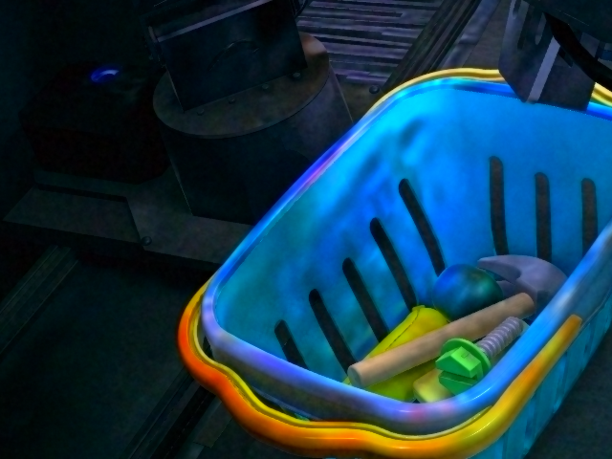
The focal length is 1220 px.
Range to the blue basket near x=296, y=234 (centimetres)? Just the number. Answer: 68.4
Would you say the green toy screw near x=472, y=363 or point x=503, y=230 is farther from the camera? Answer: point x=503, y=230
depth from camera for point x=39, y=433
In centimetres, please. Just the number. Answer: 77.8
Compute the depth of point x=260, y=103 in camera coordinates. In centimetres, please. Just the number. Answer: 79.3
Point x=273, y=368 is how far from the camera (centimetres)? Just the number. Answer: 58.4
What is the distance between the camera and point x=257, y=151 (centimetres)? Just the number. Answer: 78.4
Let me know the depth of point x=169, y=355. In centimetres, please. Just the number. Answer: 80.4
